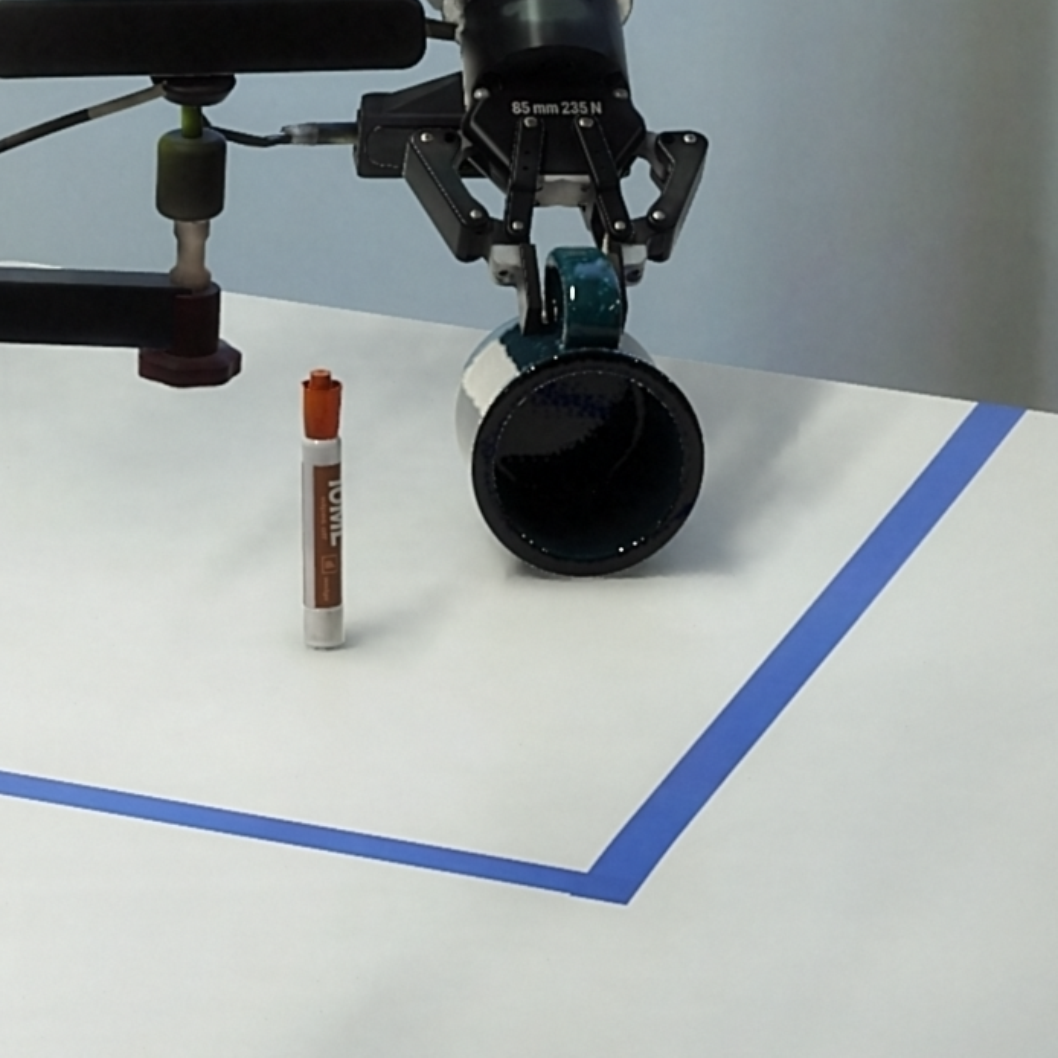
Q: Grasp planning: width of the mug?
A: 0.1 meters
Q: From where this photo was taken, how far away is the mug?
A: 3.5 meters
